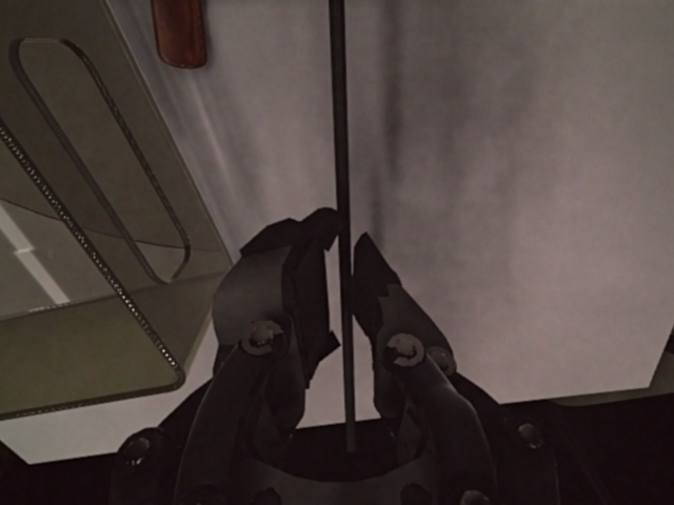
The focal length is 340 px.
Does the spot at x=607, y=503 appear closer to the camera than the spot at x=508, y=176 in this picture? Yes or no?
No.
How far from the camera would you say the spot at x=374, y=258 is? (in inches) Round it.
5
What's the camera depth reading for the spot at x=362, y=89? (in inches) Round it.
6
